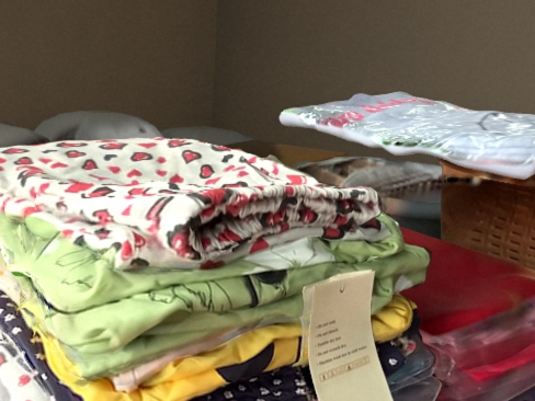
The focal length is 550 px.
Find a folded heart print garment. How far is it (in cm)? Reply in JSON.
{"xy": [149, 193], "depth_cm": 31.6}
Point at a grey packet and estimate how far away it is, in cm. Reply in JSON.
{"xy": [393, 130], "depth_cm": 44.4}
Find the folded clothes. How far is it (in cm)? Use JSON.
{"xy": [351, 374], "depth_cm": 34.4}
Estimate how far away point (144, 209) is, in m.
0.297
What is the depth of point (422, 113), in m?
0.475
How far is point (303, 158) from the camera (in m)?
1.721
